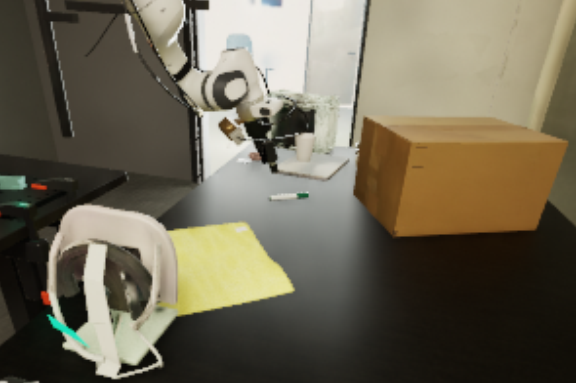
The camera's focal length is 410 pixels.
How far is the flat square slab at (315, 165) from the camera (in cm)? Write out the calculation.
Real size: about 22.1 cm
Endpoints: (285, 162), (340, 169)
Size in the image = sqrt((340 - 285)^2 + (169 - 162)^2) = 55 px
Distance from the camera = focal length * real size / size in the image = 410 * 22.1 / 55 = 164.7 cm
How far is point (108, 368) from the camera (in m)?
0.628
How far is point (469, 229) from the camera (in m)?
1.166
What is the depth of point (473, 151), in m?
1.049
